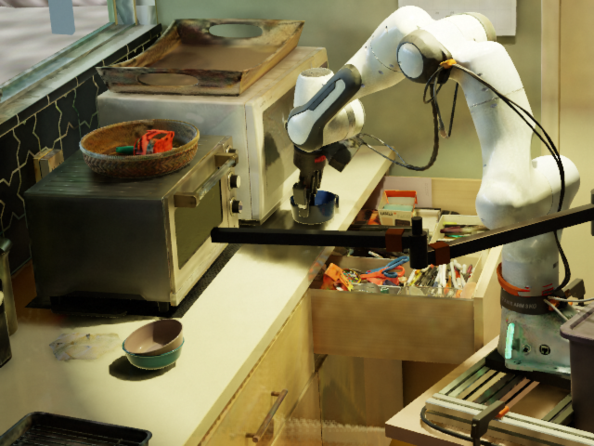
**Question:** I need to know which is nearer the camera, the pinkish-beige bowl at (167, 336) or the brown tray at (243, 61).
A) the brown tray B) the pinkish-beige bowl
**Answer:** B)

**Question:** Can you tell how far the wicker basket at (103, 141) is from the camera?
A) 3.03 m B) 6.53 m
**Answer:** A)

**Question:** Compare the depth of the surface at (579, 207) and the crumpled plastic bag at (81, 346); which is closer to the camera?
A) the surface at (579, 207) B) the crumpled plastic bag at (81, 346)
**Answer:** A)

